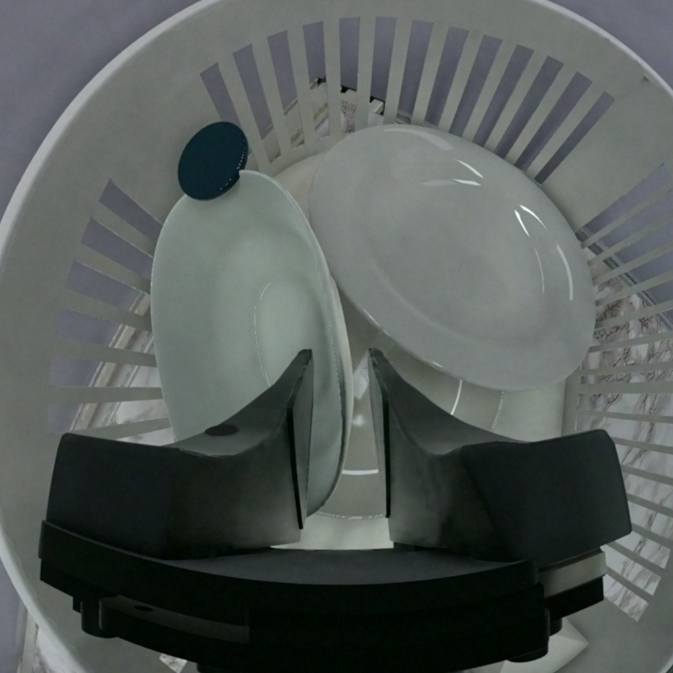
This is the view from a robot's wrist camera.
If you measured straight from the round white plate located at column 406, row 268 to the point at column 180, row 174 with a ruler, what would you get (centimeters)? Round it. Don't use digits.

Thirteen centimetres

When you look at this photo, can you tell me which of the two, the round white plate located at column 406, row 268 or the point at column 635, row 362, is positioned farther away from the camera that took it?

The point at column 635, row 362

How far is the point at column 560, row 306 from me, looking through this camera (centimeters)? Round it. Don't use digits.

Nineteen centimetres

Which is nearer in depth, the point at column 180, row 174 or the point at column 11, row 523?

The point at column 11, row 523

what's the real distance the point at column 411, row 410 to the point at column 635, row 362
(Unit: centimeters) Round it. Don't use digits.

Twenty-nine centimetres

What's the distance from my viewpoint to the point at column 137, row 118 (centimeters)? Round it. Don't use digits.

Eleven centimetres

